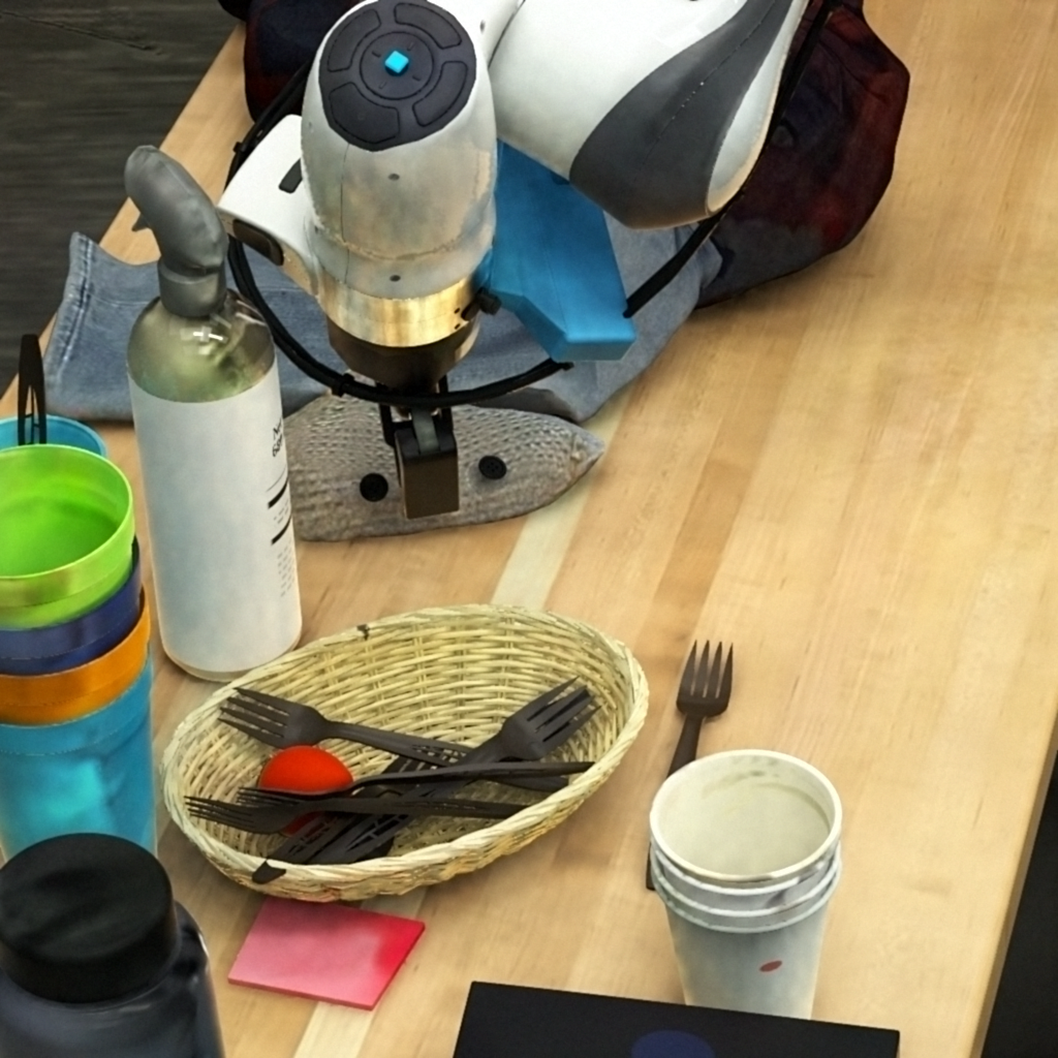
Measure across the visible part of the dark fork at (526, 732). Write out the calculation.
Physical span ≈ 2.5 cm
Edge pixels: (513, 713), (543, 757)
Span in pixels = √((543 - 513)² + (757 - 713)²) = 53 px
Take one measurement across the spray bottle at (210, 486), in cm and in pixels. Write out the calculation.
Physical span ≈ 6.9 cm
Edge pixels: (143, 493), (288, 478)
Span in pixels = √((288 - 143)² + (493 - 478)²) = 146 px
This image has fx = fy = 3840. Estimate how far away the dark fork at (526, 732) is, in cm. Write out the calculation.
Distance = focal length · physical span / span in pixels = 3840 · 2.5 / 53 = 181.1 cm
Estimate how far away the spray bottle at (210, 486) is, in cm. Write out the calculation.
Distance = focal length · physical span / span in pixels = 3840 · 6.9 / 146 = 181.5 cm
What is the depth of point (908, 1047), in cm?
167.4
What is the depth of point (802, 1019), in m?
1.615
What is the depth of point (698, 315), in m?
2.109
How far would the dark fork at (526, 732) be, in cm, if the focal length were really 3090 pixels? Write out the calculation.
Distance = focal length · physical span / span in pixels = 3090 · 2.5 / 53 = 145.8 cm
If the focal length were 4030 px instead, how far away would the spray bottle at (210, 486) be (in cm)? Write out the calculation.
Distance = focal length · physical span / span in pixels = 4030 · 6.9 / 146 = 190.5 cm
